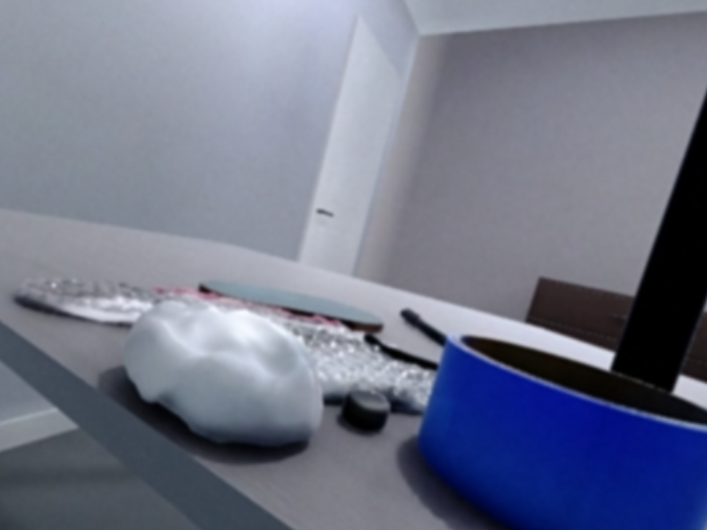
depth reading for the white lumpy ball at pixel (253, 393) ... 11.1 cm
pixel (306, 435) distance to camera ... 12.7 cm
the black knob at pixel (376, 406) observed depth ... 15.9 cm
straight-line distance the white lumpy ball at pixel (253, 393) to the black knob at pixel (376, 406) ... 6.3 cm
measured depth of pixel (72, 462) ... 98.7 cm
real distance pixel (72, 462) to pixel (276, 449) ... 131.1 cm
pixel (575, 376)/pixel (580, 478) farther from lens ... Pixel (575, 376)
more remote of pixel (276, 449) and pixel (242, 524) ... Pixel (276, 449)
